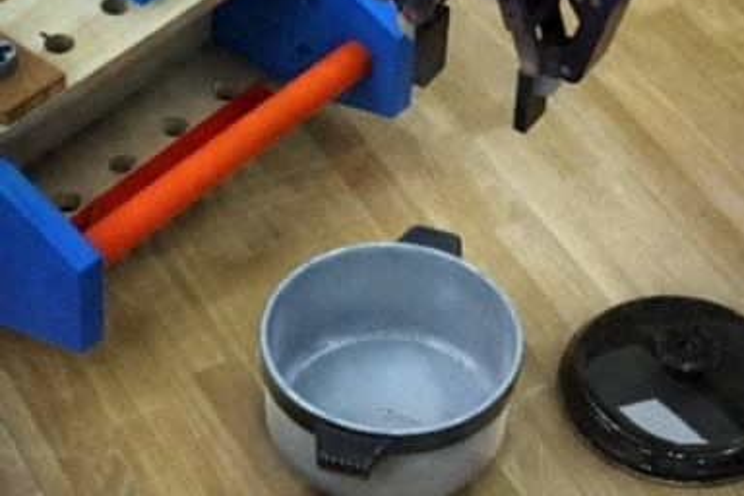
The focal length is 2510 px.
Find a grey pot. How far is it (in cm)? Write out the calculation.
Position in the image: (359, 374)
Endpoints: (259, 360), (521, 360)
Size in the image = 521 − 259 = 262 px
Actual size ≈ 12.6 cm
Depth = focal length × actual size / size in the image = 2510 × 12.6 / 262 = 120.7 cm
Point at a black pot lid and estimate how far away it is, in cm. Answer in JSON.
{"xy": [686, 425], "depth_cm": 122.4}
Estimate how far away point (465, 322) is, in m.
1.248
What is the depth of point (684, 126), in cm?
140.7
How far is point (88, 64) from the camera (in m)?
1.219
